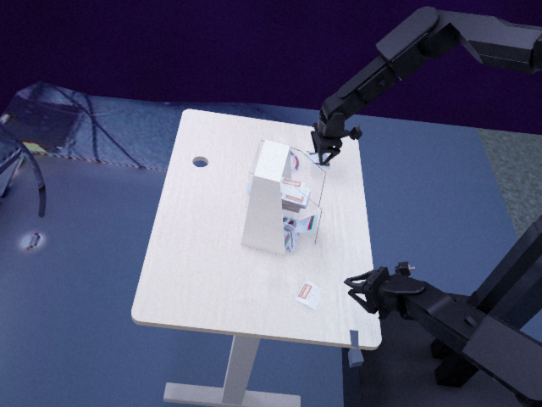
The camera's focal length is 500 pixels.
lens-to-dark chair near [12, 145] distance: 1.86 m
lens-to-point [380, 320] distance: 1.80 m
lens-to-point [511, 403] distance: 1.66 m
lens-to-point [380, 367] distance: 1.68 m
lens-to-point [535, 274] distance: 1.23 m
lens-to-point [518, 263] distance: 1.33 m
